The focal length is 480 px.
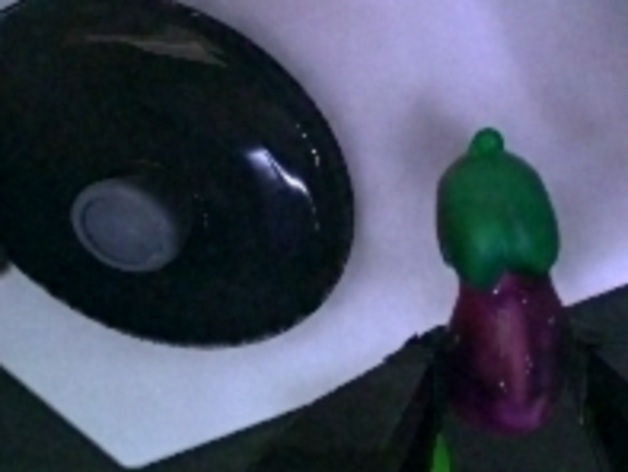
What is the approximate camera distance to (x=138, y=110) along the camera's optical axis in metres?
0.158

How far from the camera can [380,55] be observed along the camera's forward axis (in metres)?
0.143

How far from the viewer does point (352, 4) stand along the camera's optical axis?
140 millimetres

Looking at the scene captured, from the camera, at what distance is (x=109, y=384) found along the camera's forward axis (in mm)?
230

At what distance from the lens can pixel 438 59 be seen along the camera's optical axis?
5.41 inches

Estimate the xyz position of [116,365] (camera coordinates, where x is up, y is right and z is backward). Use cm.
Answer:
(-5.0, -6.5, -22.4)

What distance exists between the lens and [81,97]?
0.161 meters

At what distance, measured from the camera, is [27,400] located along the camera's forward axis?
25.3cm

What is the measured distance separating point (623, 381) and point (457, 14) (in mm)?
107

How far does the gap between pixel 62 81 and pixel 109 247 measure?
0.045 m

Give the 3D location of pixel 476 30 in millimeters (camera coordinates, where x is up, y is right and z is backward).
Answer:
(59, 48, -131)

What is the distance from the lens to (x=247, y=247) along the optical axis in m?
0.170

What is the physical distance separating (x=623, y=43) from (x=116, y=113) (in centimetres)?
14.3

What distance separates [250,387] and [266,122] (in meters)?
0.113
